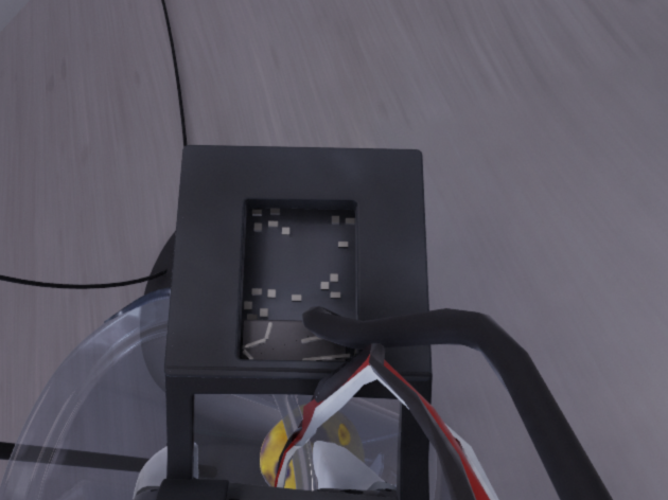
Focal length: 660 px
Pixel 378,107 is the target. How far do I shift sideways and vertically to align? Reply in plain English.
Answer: Slide 66 mm to the right and 135 mm up.
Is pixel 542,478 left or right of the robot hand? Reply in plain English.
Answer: From what I can see, right.
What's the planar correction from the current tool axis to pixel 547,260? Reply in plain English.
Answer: Adjust 154 mm to the right and 33 mm up.
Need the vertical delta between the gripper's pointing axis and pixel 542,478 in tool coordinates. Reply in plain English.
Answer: Just 79 mm down.
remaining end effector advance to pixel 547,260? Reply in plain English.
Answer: 193 mm or so.
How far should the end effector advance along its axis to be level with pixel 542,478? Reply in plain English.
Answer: 142 mm more.
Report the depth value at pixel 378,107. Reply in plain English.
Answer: 522 mm or so.
